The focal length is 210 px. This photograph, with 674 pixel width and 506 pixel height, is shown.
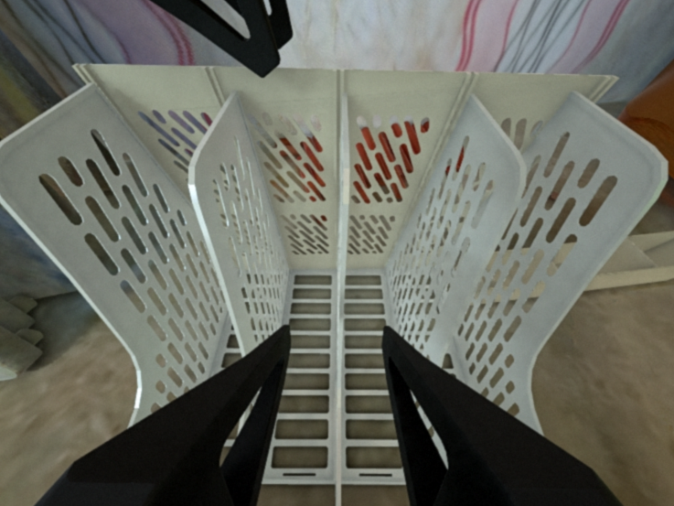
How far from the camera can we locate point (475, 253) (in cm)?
12.9

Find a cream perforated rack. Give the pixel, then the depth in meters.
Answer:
(279, 86), 0.138 meters

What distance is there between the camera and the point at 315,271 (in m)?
0.351

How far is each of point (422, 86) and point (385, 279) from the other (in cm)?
25.6

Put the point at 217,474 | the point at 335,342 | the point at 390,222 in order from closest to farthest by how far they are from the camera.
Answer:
the point at 217,474
the point at 390,222
the point at 335,342

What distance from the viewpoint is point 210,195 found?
11.3 centimetres

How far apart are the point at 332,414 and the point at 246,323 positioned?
0.174 metres

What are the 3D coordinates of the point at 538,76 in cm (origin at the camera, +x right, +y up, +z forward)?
(12.4, 10.9, 12.7)

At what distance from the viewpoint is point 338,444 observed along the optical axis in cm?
16.0

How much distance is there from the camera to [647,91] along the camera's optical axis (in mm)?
471

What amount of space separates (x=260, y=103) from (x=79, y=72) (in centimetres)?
11.3

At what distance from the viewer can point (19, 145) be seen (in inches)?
4.13

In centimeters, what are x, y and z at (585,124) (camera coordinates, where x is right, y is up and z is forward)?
(15.2, 7.9, 12.6)

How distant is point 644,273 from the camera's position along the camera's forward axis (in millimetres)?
288

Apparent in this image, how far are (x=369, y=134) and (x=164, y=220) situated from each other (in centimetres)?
51.1

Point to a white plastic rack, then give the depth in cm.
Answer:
(63,139), 12.2 cm

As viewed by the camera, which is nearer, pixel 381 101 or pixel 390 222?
pixel 381 101

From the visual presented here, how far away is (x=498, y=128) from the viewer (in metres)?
0.113

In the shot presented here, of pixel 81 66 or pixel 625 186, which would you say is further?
pixel 81 66
